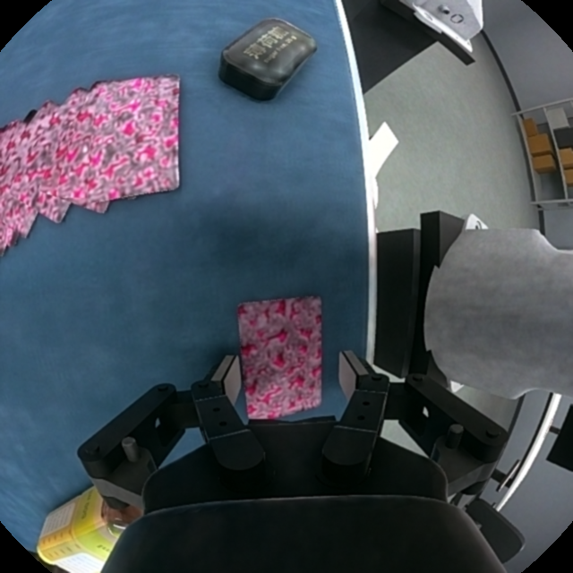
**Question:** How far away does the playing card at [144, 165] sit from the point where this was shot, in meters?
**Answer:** 0.120m

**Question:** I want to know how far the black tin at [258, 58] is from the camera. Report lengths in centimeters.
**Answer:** 11.6cm

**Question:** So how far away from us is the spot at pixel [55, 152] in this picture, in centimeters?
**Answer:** 9.8cm

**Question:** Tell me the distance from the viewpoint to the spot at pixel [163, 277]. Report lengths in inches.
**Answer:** 5.4in

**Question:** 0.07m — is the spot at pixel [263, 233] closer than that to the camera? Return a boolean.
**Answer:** false

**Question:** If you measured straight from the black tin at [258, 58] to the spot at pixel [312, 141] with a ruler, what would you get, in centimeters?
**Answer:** 7.1cm

